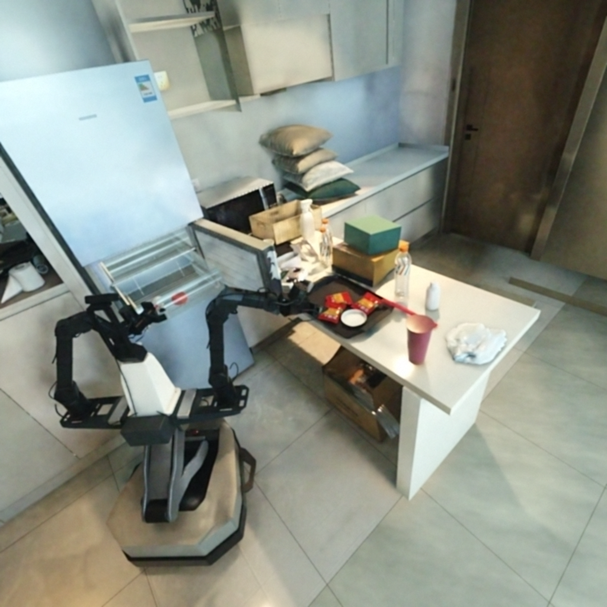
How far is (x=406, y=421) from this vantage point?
4.023ft

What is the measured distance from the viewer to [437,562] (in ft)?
4.52

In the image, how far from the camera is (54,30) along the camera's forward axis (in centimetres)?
156.6

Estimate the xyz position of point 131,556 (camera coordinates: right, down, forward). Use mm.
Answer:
(-746, 1099, 1413)

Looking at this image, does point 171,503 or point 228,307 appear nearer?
point 228,307

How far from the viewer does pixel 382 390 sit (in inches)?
64.07

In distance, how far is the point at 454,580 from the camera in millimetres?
1325

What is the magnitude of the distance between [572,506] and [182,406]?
1.79 m

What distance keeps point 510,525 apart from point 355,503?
0.68m

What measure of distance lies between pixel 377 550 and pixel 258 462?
731mm

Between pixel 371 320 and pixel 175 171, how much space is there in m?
1.14

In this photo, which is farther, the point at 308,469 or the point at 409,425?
the point at 308,469

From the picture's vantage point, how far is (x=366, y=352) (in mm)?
1235

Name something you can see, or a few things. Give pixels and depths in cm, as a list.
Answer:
- white pillow (333, 173): 238.8 cm
- fridge door (127, 149): 136.8 cm
- gold carton (384, 264): 154.3 cm
- white plastic bag (478, 345): 115.4 cm

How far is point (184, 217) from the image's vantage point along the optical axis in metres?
1.64

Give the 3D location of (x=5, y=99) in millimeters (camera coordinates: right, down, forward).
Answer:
(-999, -685, 1091)

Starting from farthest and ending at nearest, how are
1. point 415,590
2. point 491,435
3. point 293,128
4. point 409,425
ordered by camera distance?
point 293,128
point 491,435
point 415,590
point 409,425

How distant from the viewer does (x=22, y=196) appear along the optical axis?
4.218 ft
